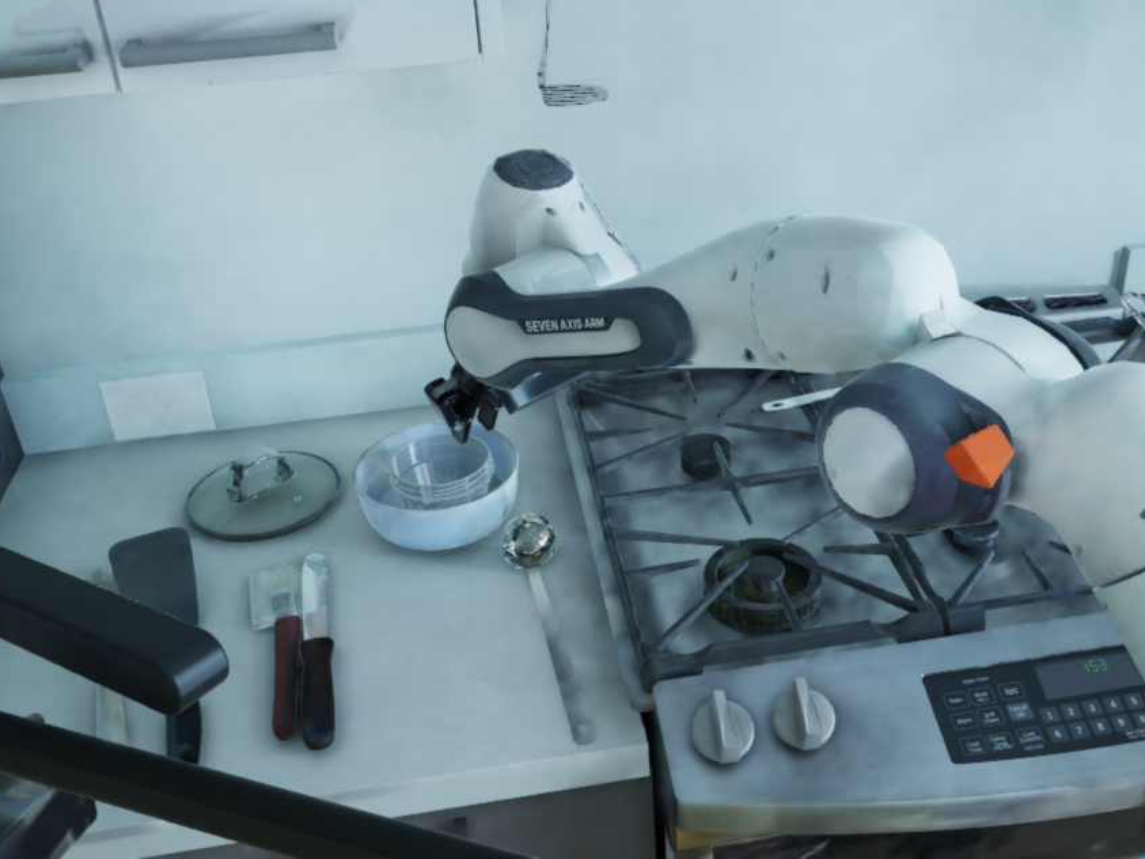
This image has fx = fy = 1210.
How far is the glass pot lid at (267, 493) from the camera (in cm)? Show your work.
Physical span ≈ 17.3 cm
Edge pixels: (200, 532), (327, 459)
Apparent span = √((327 - 200)² + (532 - 459)²) = 146 px
Distance from the camera = focal length · physical span / apparent span = 1210 · 17.3 / 146 = 143.4 cm
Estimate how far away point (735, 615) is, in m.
1.165
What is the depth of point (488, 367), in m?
0.973
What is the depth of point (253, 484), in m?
1.351
